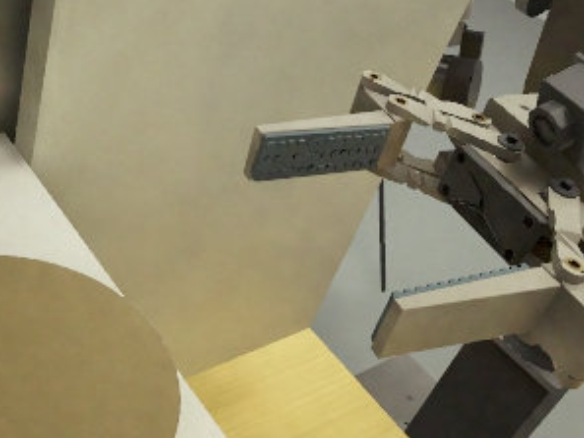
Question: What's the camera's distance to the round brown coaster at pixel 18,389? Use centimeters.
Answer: 19.1 cm

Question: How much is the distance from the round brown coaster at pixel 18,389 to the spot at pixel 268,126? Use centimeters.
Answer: 11.7 cm

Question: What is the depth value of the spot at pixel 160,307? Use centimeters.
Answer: 39.3 cm

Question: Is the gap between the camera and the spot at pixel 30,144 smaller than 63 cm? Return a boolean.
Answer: true

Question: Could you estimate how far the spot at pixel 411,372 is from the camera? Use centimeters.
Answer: 143.3 cm

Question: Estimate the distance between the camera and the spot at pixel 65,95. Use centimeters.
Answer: 26.4 cm

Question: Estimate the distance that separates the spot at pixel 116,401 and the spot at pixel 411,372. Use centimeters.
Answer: 129.1 cm

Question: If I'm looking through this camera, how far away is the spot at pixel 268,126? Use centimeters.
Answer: 25.2 cm

